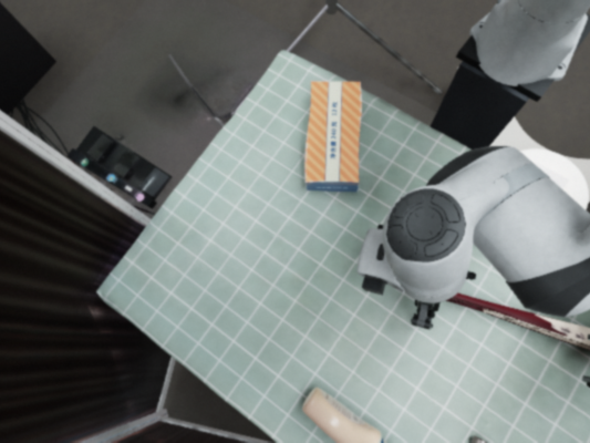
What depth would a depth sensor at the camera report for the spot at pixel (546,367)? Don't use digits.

sixty-six centimetres

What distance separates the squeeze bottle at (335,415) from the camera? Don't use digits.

sixty centimetres

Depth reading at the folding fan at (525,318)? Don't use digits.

sixty-five centimetres

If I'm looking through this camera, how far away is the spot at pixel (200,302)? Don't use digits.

seventy-three centimetres

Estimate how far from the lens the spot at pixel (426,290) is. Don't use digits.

forty-seven centimetres

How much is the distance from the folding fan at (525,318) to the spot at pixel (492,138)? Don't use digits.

forty-four centimetres

